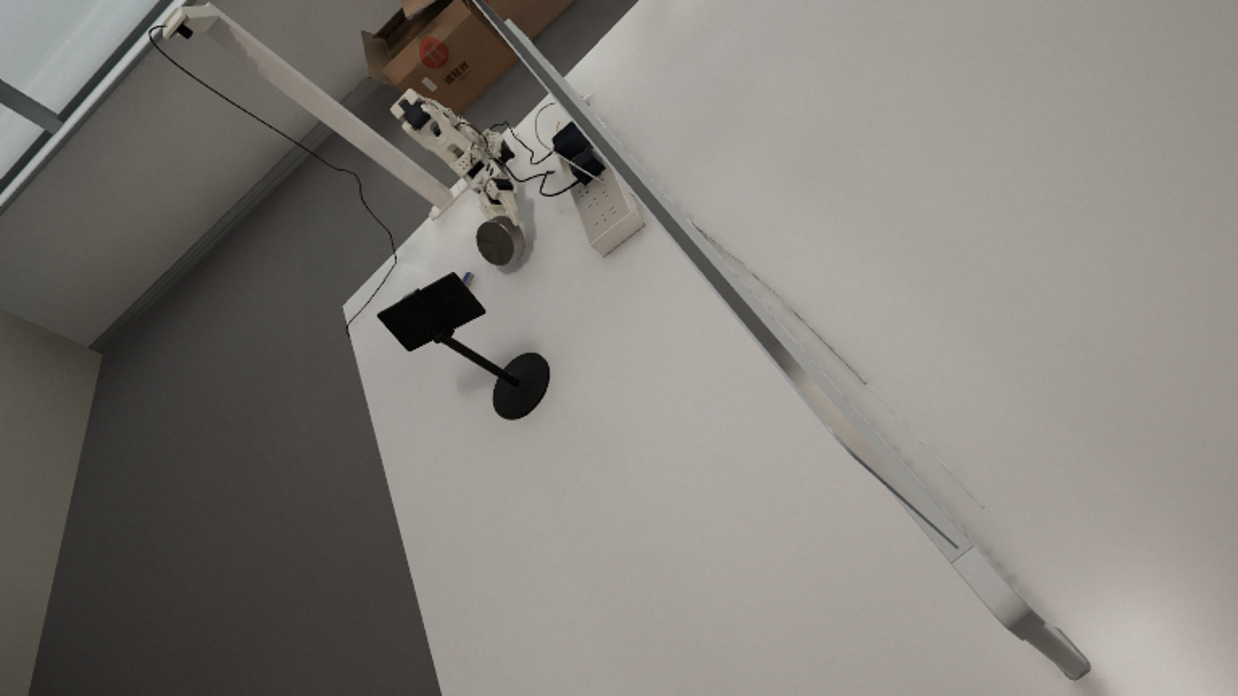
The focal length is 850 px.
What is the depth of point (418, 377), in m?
1.460
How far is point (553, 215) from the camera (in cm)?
143.7
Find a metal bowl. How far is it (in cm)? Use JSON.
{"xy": [503, 236], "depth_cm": 138.1}
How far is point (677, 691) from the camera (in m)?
0.903
